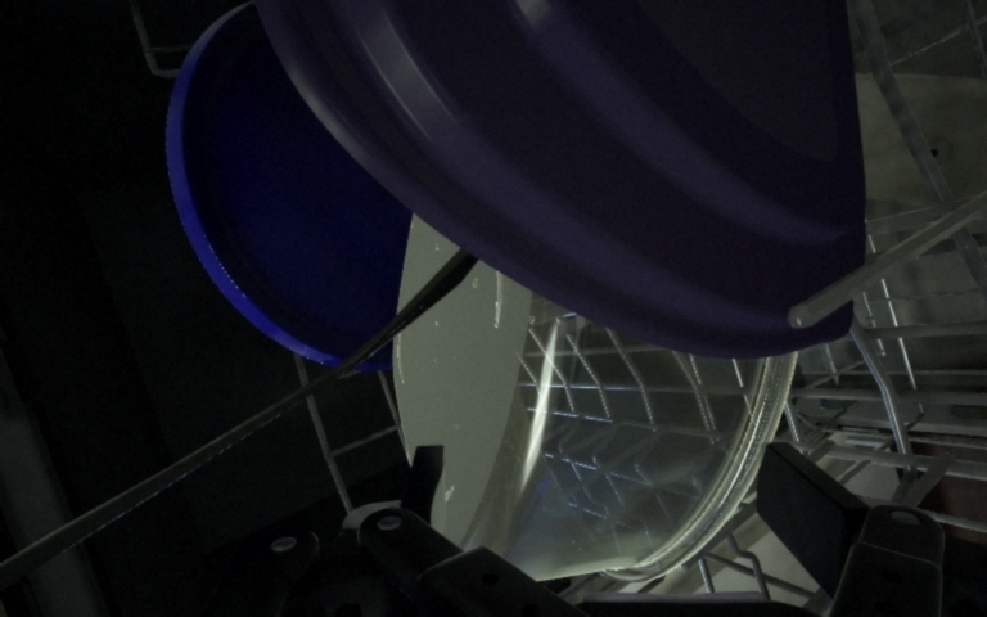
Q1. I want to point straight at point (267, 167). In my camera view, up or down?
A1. Looks like up.

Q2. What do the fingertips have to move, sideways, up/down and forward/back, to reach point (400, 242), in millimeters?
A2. To get to point (400, 242): 77 millimeters left, 58 millimeters up and 133 millimeters forward.

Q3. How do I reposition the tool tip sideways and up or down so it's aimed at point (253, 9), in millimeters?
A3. About 132 millimeters left and 160 millimeters up.

